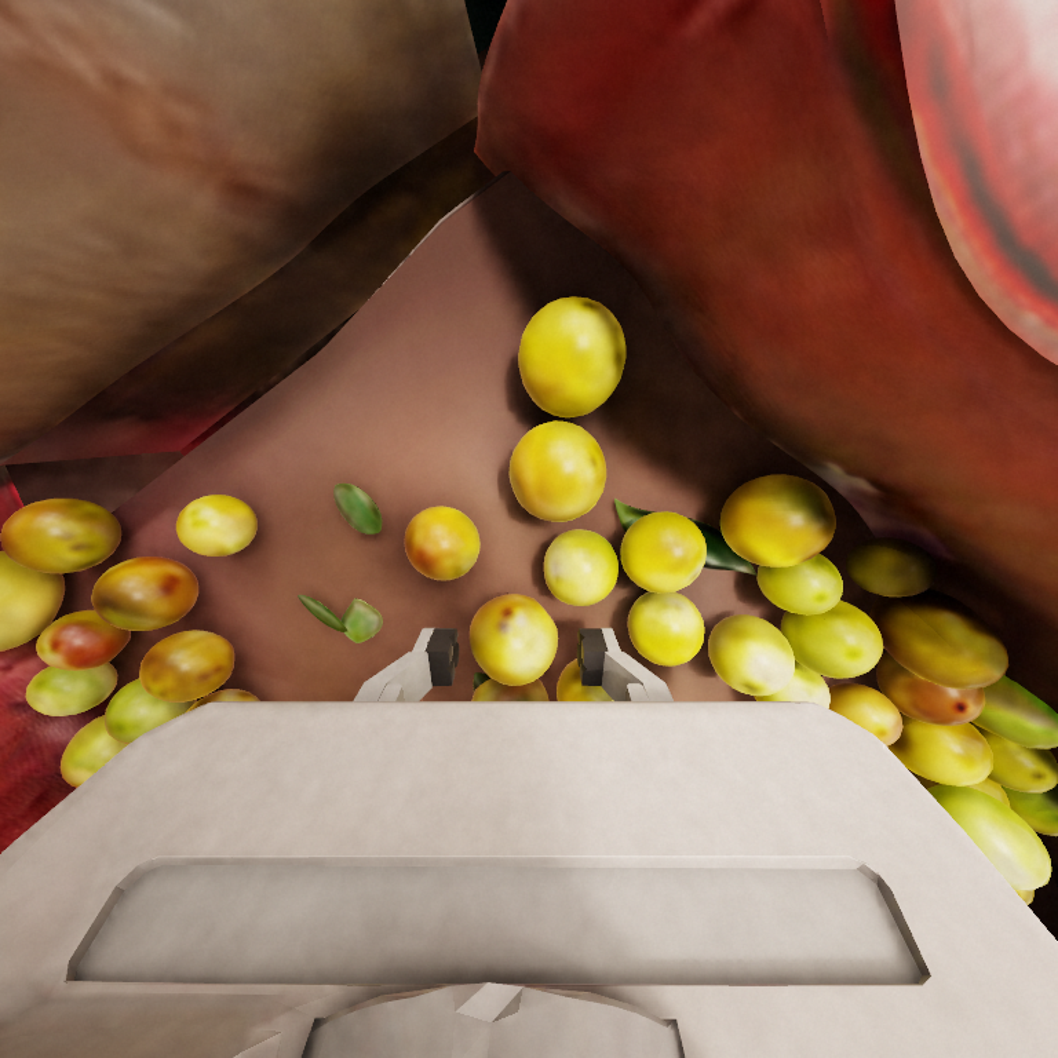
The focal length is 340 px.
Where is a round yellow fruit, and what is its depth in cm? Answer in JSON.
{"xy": [506, 650], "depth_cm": 13.9}
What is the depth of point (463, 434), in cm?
15.2
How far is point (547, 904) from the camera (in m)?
0.063
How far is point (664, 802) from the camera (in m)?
0.076
